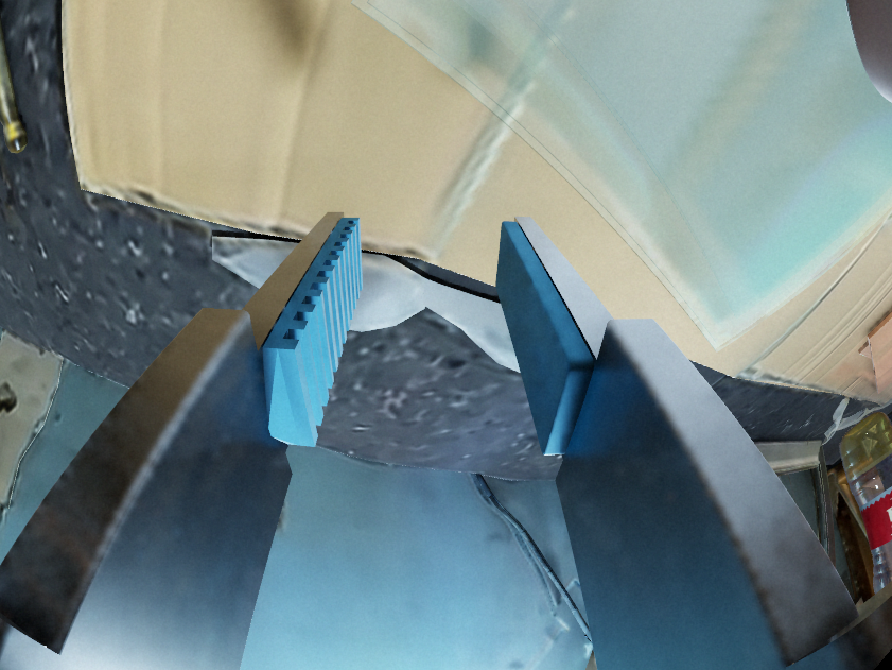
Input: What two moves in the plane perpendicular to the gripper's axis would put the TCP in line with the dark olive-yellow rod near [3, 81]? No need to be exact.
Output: left 16 cm / up 6 cm
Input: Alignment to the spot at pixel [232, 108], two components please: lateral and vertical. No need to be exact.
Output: left 6 cm / up 3 cm
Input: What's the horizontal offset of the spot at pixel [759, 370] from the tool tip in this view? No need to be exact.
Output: right 21 cm
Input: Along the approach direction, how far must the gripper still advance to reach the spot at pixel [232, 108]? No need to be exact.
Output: ~3 cm
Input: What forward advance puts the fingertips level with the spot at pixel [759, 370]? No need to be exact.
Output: ~7 cm
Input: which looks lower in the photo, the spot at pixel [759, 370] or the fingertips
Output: the spot at pixel [759, 370]
